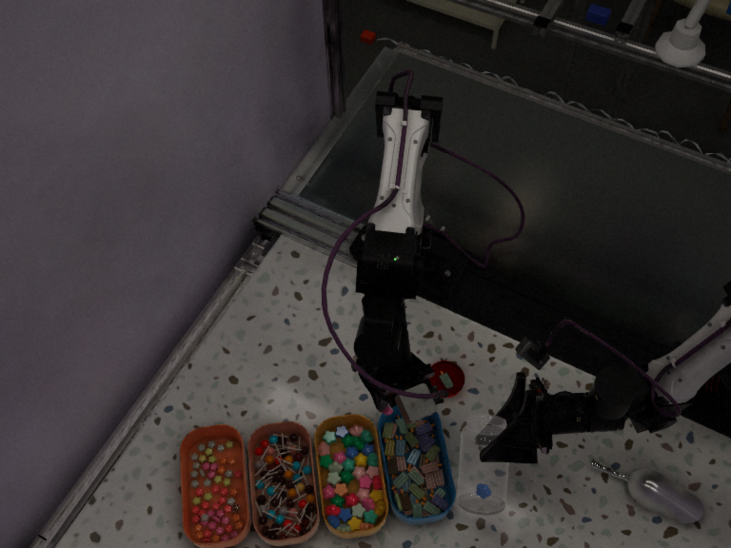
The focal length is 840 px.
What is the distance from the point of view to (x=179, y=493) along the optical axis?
1.342m

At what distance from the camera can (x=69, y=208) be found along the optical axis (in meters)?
1.088

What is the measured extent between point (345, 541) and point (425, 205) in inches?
25.86

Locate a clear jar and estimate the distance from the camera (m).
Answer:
(484, 489), 1.195 m

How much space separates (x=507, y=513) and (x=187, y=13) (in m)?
0.882

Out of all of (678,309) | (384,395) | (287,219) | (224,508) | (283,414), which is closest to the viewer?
(384,395)

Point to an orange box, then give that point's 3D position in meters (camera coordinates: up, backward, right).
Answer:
(193, 440), at (-0.272, -1.371, -0.279)

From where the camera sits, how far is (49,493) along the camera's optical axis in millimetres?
1338

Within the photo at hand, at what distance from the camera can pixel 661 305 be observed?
150.9 cm

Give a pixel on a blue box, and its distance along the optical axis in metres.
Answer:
[429,518], 1.285 metres

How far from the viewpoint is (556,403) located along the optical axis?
118.1 cm

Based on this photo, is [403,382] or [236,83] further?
[236,83]

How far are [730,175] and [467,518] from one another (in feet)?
2.863

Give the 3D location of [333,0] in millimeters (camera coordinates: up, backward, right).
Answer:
(484, -1491, -56)

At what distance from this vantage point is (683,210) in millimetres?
1618

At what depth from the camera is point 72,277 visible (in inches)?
45.57

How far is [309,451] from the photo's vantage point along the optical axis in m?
1.367

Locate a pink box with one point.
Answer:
(274,429)

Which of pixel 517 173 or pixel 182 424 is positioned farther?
pixel 517 173

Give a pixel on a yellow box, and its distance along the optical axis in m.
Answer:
(320, 432), 1.367 m

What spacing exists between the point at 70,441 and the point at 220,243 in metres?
0.428

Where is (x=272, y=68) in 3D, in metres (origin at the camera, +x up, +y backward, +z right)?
(0.351, -1.439, -0.158)
